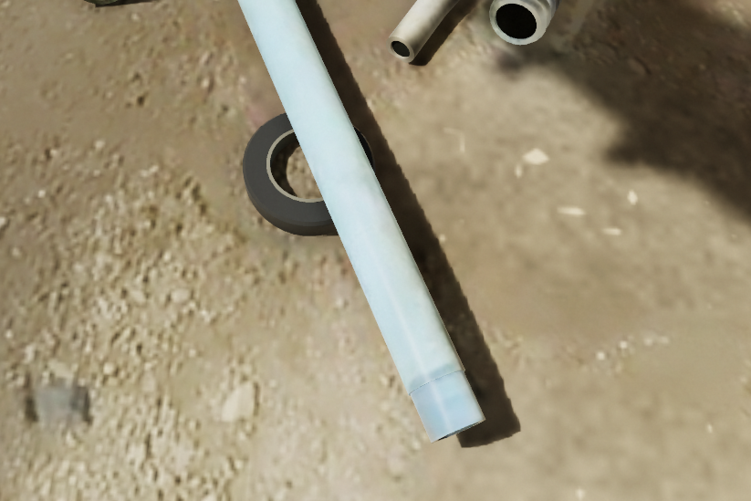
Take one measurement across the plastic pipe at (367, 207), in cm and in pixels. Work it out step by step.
Actual span ≈ 2.9 cm
Opposite edges: (334, 222), (386, 199)
Span in the image = √((386 - 334)² + (222 - 199)²) = 57 px
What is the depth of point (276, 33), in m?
0.398
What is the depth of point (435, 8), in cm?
44.6
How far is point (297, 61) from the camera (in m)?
0.392
